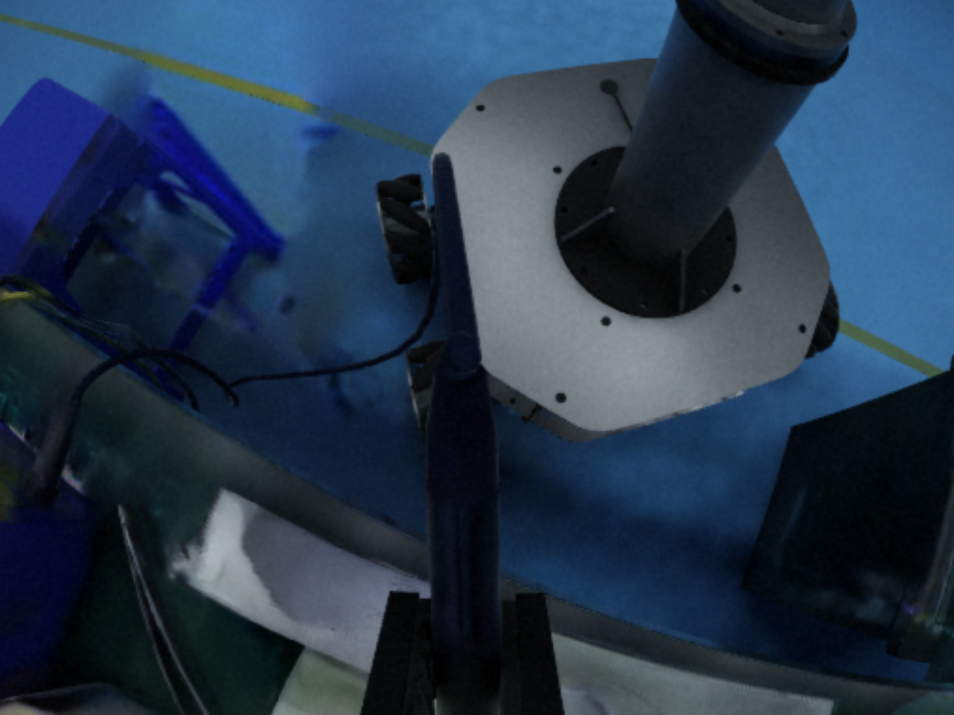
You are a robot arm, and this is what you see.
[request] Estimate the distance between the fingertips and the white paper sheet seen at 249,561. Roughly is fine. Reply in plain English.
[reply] Distance from the fingertips to the white paper sheet seen at 249,561: 5in.
